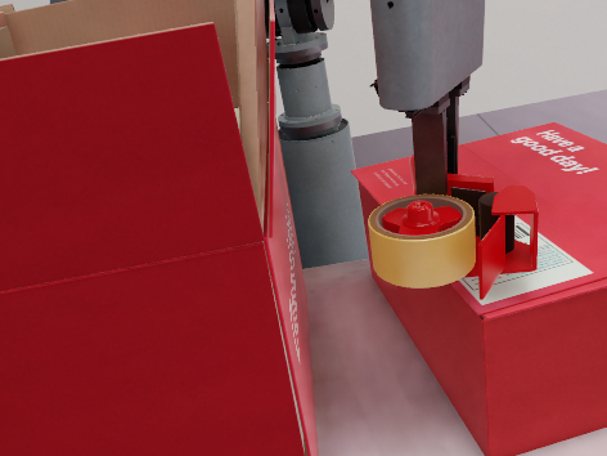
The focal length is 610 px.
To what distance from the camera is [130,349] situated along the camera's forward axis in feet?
1.539

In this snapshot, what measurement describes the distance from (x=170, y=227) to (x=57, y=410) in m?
0.192

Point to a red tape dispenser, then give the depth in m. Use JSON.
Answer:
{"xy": [453, 242], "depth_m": 0.476}

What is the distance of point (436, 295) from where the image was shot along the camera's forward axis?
24.71 inches

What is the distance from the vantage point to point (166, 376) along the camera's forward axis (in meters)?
0.482

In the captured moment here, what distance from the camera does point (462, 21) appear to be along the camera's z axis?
50.1 centimetres

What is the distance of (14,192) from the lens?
404 millimetres

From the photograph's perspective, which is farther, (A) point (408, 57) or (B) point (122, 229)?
(A) point (408, 57)

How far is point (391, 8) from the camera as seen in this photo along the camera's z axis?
441mm

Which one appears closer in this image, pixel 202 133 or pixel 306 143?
pixel 202 133

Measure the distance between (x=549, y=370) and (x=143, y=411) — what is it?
0.364 m

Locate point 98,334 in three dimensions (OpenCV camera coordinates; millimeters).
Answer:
(-155, 80, 461)

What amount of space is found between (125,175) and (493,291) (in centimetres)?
32.8

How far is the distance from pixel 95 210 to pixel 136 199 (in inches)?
1.15

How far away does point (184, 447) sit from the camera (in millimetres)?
515

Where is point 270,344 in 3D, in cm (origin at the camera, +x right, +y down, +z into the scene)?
(-2.6, 9.2, 47.5)

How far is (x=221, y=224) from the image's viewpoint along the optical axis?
42.7 cm

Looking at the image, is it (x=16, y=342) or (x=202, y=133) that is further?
(x=16, y=342)
